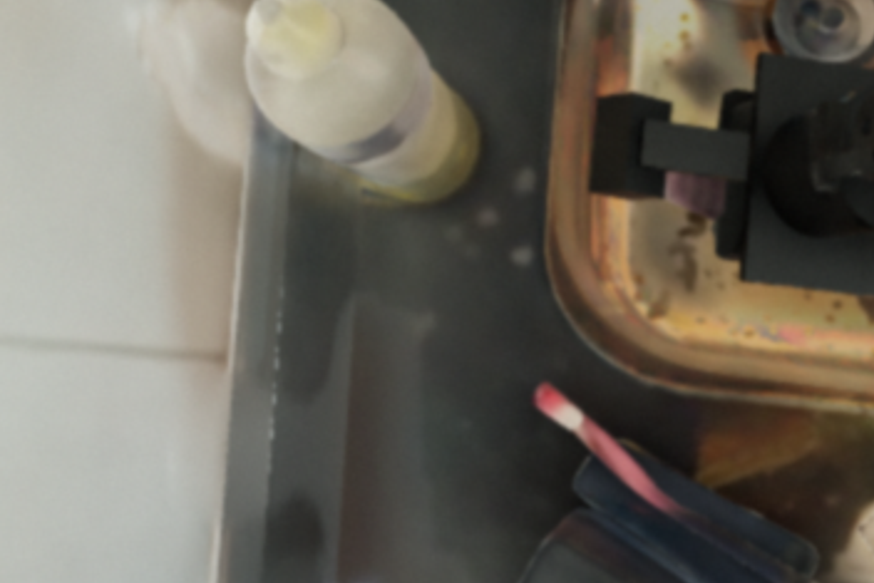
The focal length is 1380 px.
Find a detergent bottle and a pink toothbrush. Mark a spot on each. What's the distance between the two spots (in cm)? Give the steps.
Detergent bottle: at (341, 105), depth ≈ 48.5 cm
Pink toothbrush: at (552, 405), depth ≈ 57.9 cm
Gap in the image plane ≈ 14.4 cm
Depth gap = 57.9 - 48.5 = 9.4 cm
Total distance = √(gap in the image plane² + depth gap²) = √(14.4² + 9.4²) = 17.2 cm
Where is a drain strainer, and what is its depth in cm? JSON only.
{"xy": [850, 6], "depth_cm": 83.6}
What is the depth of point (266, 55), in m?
0.455
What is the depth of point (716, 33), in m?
0.837
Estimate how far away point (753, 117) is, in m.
0.612
